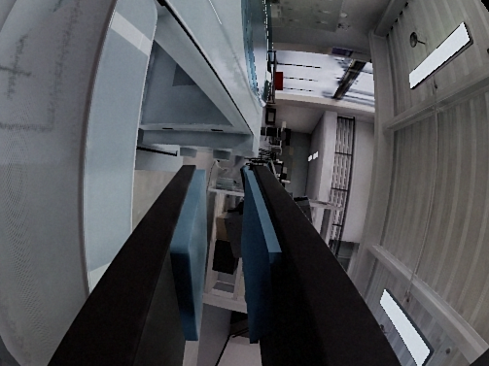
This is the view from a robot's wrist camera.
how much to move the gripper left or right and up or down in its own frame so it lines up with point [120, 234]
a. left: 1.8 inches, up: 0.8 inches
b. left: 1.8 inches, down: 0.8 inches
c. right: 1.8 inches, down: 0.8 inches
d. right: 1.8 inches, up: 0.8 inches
b
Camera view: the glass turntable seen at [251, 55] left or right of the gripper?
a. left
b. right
b
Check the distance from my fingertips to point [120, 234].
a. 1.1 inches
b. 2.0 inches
b
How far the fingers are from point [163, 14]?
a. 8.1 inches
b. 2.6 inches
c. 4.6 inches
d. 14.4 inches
c
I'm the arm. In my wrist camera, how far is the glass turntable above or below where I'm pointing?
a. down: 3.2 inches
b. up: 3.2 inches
b
